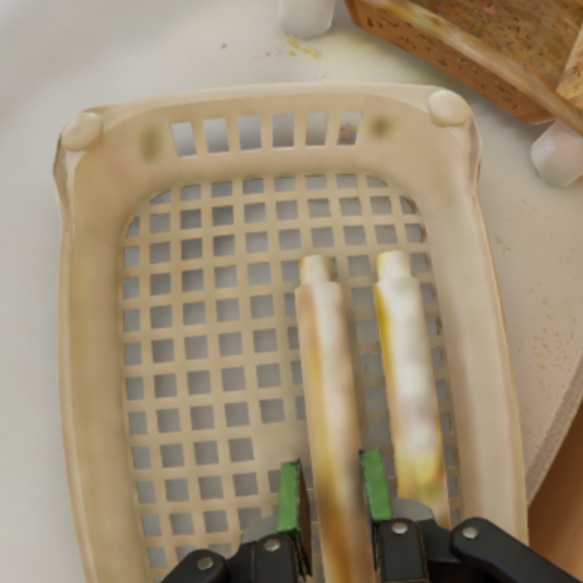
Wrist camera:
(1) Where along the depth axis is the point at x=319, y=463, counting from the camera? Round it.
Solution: 15 cm.
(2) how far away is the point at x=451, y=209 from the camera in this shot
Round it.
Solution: I'd estimate 18 cm.
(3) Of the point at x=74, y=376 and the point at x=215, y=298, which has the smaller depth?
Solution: The point at x=74, y=376 is closer.
